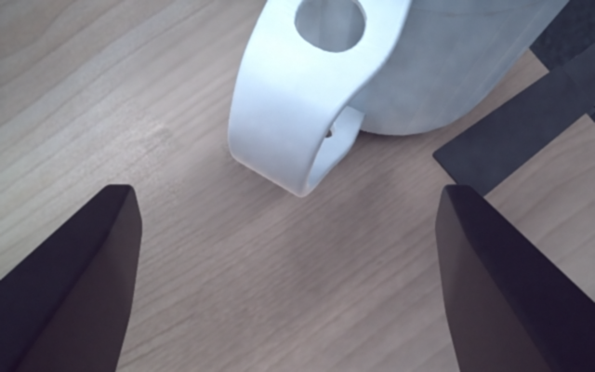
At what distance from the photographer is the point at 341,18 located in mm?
136

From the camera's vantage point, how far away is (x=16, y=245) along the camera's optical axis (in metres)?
0.193

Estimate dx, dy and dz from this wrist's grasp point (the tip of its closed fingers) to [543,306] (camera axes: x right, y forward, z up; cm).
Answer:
(3.0, -3.0, -1.1)

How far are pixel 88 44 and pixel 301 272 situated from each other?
11.1cm

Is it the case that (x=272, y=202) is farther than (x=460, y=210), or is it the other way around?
(x=272, y=202)

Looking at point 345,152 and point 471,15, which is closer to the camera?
point 471,15

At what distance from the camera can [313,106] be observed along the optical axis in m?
0.113

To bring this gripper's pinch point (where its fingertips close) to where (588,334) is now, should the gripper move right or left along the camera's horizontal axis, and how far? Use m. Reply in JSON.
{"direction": "right", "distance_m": 0.034}

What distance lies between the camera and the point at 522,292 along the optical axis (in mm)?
72

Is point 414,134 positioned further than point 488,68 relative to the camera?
Yes

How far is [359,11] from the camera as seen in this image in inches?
5.10

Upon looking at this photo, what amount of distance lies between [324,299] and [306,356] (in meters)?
0.018

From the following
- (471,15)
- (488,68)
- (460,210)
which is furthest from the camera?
(488,68)

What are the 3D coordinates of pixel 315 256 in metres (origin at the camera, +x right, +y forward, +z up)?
(0.006, 0.193, -0.023)

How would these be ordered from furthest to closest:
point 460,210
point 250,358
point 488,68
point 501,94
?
point 501,94 → point 250,358 → point 488,68 → point 460,210

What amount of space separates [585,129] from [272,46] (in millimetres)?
138

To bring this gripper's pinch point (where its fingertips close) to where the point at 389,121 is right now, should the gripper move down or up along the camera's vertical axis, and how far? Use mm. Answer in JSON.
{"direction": "up", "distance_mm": 24}

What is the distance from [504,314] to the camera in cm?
7.3

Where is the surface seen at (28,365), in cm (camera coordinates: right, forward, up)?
(-2.9, 6.5, -2.0)

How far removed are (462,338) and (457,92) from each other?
0.305ft

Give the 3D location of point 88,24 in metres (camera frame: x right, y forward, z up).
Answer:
(-0.075, 0.213, 0.058)

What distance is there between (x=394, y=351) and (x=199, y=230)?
7.3 cm

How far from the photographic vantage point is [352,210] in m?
0.197

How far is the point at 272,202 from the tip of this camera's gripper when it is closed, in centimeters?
9.8

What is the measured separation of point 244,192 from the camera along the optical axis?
0.650 ft

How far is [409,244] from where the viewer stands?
194 mm

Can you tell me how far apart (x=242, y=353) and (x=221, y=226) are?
0.041 metres
